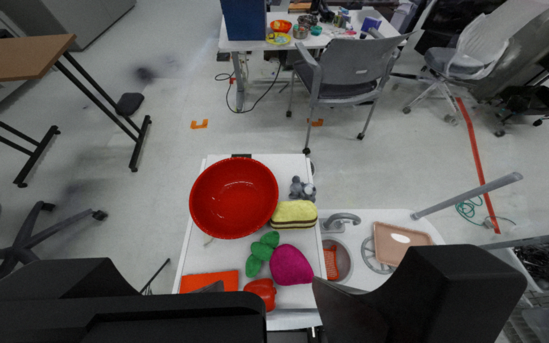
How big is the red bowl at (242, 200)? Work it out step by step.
Physical span: about 15.9 cm
Edges: (190, 212), (277, 183)
Span in pixels = sqrt((277 - 190)^2 + (212 - 183)^2) = 92 px
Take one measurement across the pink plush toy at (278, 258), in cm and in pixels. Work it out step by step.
Physical span: about 10.0 cm
Edges: (251, 251), (310, 266)
Span in pixels = sqrt((310 - 251)^2 + (266 - 251)^2) = 61 px
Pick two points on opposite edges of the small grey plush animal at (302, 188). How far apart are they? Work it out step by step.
Physical span: about 5.3 cm
Edges: (290, 186), (316, 191)
Span in pixels = sqrt((316 - 290)^2 + (191 - 186)^2) = 26 px
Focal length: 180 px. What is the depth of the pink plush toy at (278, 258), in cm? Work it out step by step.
Depth = focal length * physical span / span in pixels = 180 * 10.0 / 61 = 29.5 cm
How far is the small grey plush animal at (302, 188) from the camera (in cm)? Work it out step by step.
Depth = focal length * physical span / span in pixels = 180 * 5.3 / 26 = 36.7 cm
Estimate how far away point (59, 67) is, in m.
0.898
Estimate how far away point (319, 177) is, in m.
1.330
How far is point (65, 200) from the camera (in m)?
1.233
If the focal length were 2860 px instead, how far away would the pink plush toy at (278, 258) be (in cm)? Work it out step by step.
Depth = focal length * physical span / span in pixels = 2860 * 10.0 / 61 = 468.9 cm
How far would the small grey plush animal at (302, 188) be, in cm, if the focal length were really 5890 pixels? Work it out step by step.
Depth = focal length * physical span / span in pixels = 5890 * 5.3 / 26 = 1200.7 cm
